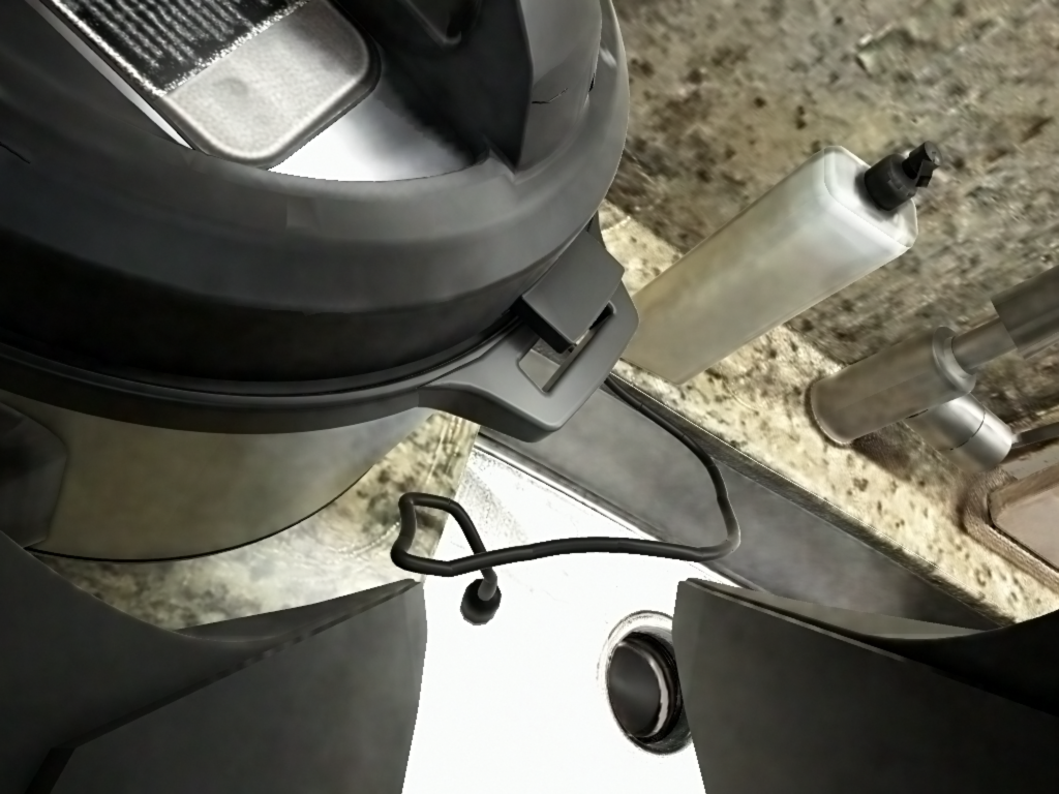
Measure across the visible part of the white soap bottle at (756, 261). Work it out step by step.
Actual span ~ 6.6 cm
Opposite edges: (731, 218), (791, 319)
Span in pixels = sqrt((791 - 731)**2 + (319 - 218)**2) = 117 px
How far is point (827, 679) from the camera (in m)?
0.065
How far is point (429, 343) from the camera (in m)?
0.199
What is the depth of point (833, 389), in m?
0.592
